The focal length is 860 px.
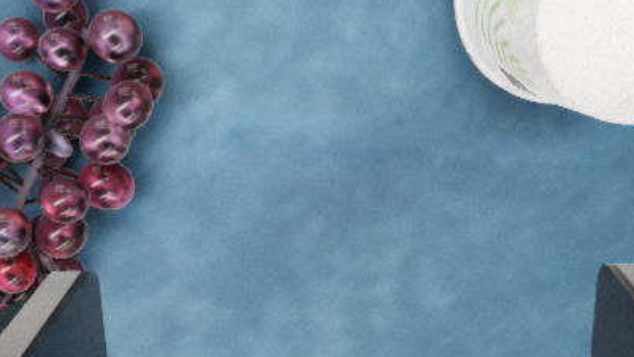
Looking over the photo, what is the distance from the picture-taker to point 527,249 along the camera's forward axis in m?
0.331

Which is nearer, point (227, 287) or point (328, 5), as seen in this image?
point (328, 5)

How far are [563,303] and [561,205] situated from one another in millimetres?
41

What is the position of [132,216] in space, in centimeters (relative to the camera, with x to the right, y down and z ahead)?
(-7.0, 1.5, 33.2)

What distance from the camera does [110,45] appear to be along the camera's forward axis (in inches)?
11.31

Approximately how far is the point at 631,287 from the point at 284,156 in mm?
202

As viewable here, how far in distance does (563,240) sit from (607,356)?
19.5cm

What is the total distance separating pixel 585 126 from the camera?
1.040ft

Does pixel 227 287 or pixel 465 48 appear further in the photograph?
pixel 227 287

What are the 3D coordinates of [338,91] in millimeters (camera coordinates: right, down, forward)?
(8, -32, 316)

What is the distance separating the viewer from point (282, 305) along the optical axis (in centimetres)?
34.0

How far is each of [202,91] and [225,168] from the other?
30 millimetres

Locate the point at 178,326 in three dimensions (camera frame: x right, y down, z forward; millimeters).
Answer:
(-55, 59, 344)

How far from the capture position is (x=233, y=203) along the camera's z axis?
0.329 metres

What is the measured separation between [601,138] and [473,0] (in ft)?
0.260

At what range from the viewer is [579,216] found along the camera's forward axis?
1.072 feet

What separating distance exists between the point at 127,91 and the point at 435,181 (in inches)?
4.61

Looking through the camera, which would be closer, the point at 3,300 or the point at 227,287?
the point at 3,300

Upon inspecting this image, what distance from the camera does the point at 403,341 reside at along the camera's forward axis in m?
0.343

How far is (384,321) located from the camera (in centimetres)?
34.1

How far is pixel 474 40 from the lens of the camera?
291 mm
